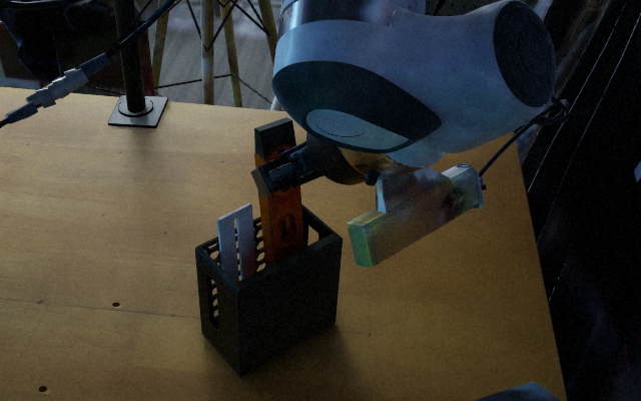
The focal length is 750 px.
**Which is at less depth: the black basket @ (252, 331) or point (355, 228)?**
Point (355, 228)

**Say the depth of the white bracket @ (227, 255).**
777 millimetres

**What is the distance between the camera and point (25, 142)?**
1125 millimetres

